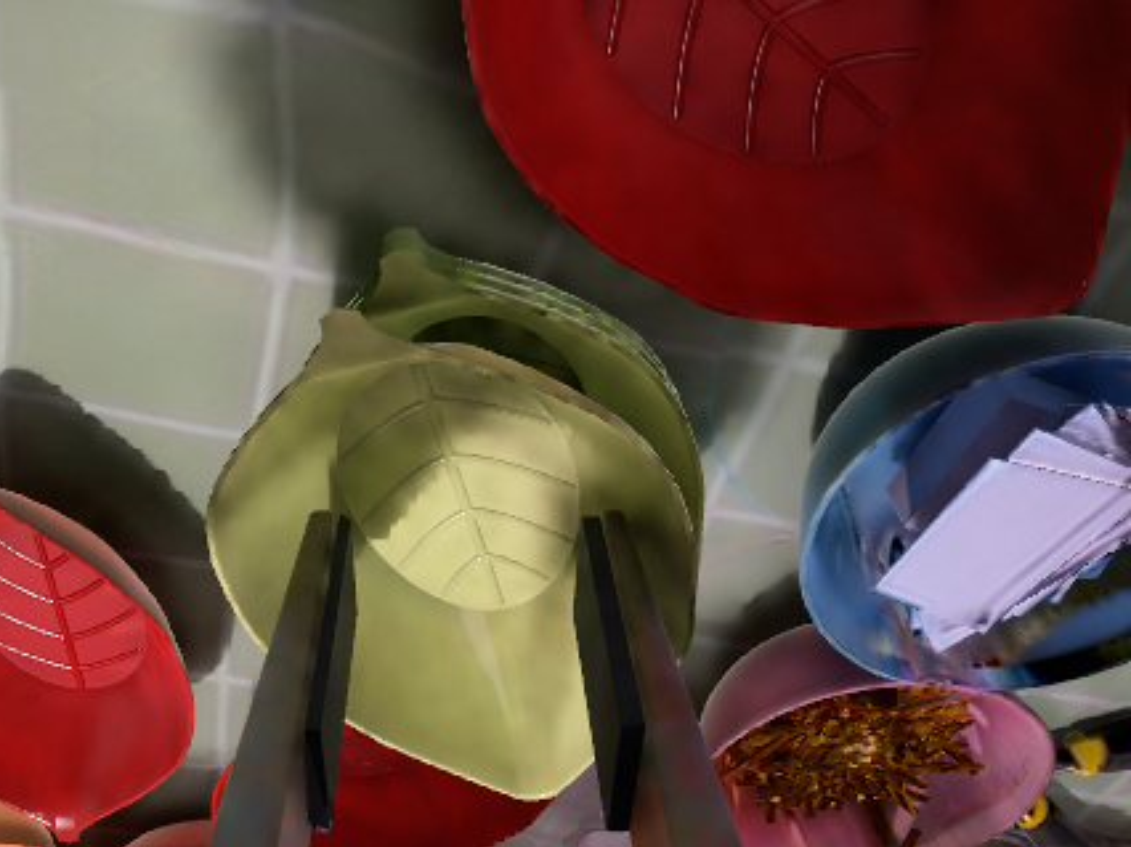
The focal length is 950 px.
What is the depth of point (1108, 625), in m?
0.193
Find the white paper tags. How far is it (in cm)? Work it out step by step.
Pixel: (1020, 524)
Edge pixels: (905, 607), (1106, 406)
Apparent size = sqrt((1106 - 905)^2 + (607 - 406)^2) = 284 px
True size ≈ 4.9 cm
Distance from the camera = focal length * true size / apparent size = 950 * 4.9 / 284 = 16.4 cm
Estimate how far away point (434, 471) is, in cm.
16.0
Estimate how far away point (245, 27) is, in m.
0.148
